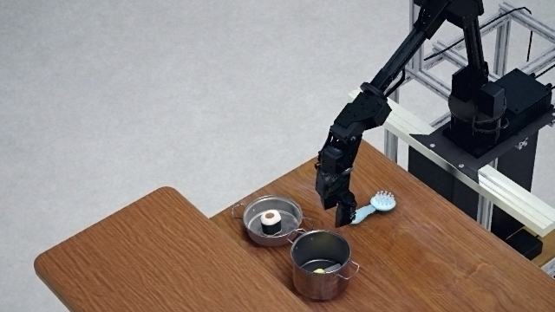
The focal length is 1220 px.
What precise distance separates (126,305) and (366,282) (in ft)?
1.342

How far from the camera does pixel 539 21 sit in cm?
240.0

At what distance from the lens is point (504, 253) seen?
1996 mm

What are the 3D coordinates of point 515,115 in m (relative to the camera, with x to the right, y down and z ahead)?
(0.418, -0.071, 2.134)

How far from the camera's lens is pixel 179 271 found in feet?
5.982

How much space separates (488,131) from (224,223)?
1.556ft

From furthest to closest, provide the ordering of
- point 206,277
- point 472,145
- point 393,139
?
point 393,139 → point 472,145 → point 206,277

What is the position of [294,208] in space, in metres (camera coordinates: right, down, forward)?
(0.029, 0.089, 2.065)

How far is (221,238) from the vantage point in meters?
1.871

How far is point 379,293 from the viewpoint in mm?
1943

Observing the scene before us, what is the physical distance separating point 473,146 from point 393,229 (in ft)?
0.717

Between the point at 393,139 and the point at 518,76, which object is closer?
the point at 518,76

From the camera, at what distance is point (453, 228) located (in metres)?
2.044

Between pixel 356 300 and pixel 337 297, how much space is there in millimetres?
31

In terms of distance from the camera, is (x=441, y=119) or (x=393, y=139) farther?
(x=393, y=139)

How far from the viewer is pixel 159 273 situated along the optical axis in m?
1.823

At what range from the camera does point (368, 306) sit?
1923mm
